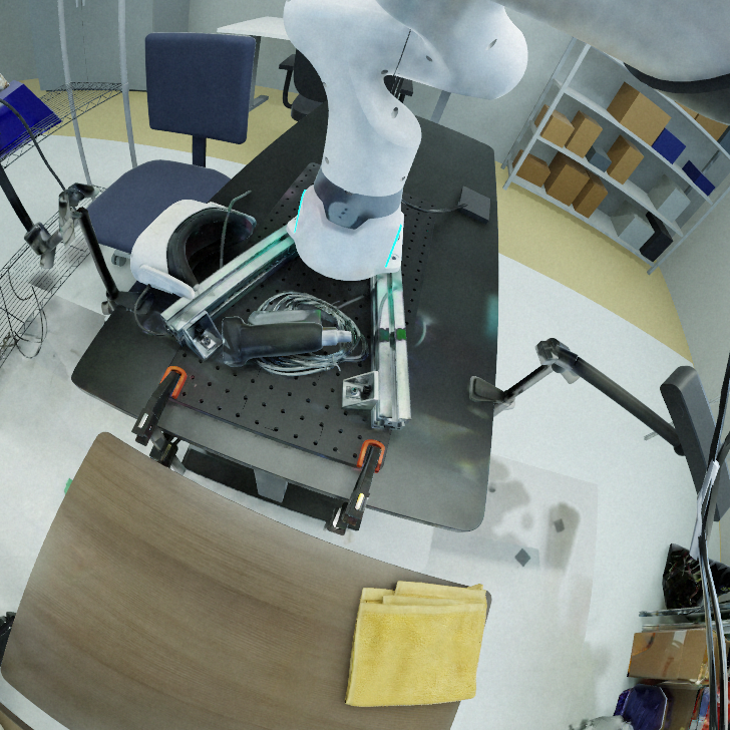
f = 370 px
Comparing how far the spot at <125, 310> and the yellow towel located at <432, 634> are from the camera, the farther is the spot at <125, 310>.
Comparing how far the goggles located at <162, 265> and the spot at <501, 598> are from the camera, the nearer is the goggles located at <162, 265>.
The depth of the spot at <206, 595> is 38 cm.
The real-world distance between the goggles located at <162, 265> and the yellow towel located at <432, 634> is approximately 61 cm.
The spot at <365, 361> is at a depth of 51 cm.
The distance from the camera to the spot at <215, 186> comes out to 108 cm.
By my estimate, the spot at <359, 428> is 46 cm from the camera.
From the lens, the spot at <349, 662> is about 37 cm away.
